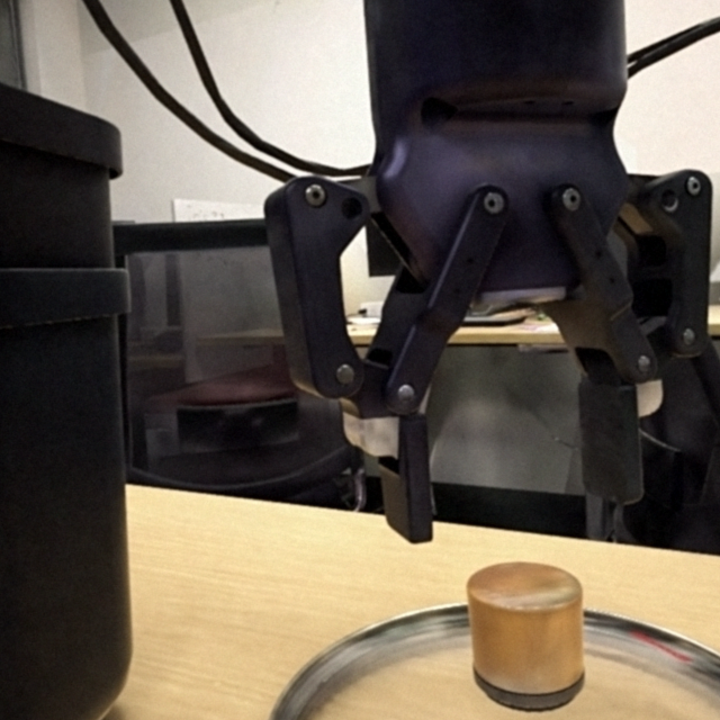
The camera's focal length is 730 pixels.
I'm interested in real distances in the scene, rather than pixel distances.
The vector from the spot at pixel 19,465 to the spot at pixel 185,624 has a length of 171 millimeters.
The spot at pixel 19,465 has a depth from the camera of 206 millimeters.
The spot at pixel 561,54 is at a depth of 180 millimeters.
